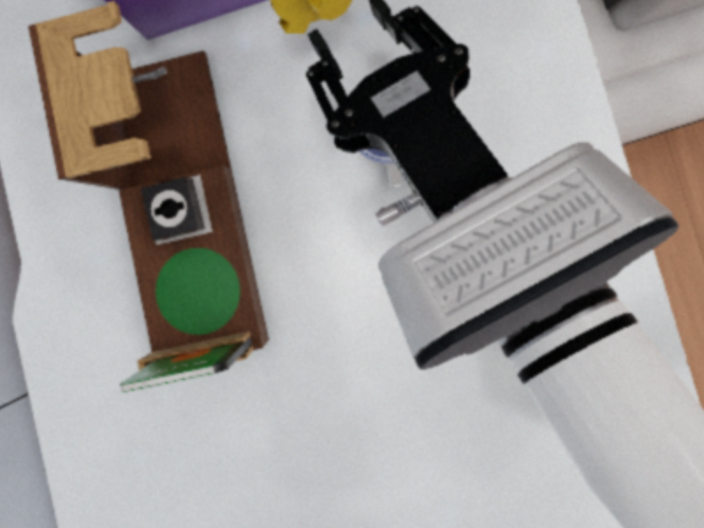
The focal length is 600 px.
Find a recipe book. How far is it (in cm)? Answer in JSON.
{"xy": [180, 366], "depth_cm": 44.0}
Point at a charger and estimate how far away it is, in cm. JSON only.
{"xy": [171, 198], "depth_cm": 50.7}
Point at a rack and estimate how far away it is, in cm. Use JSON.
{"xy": [194, 300], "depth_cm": 52.7}
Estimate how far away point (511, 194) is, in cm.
21.0
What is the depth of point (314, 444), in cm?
55.1
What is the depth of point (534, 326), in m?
0.261
